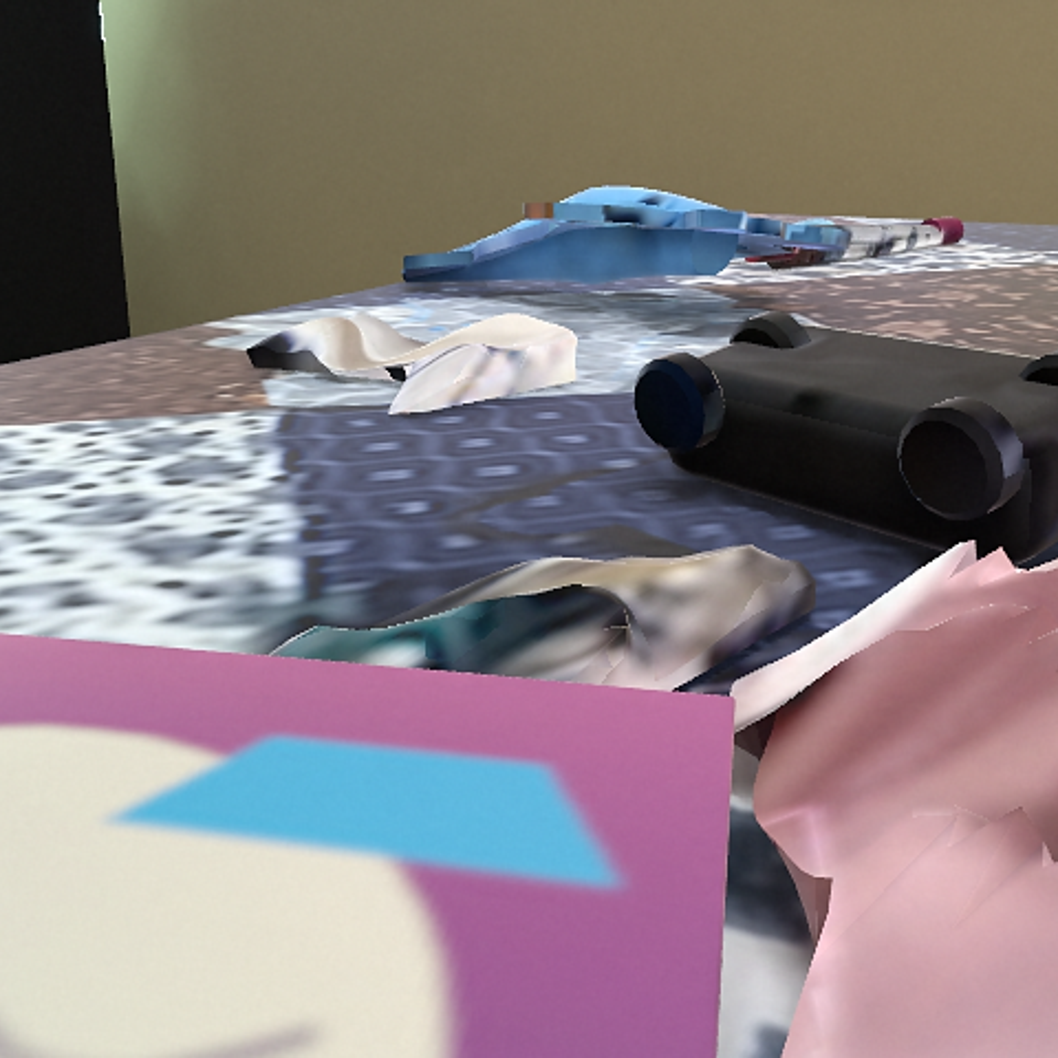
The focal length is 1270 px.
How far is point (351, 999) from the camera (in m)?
0.096
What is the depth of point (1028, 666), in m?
0.146
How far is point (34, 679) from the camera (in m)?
0.150
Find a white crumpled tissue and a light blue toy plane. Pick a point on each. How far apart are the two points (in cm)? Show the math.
White crumpled tissue: pixel (525, 344), depth ≈ 39.1 cm
Light blue toy plane: pixel (574, 236), depth ≈ 52.7 cm
Gap across the image ≈ 7.2 cm
Depth gap = 52.7 - 39.1 = 13.6 cm
Distance = sqrt(gap across the image^2 + depth gap^2) = sqrt(7.2^2 + 13.6^2) = 15.4 cm
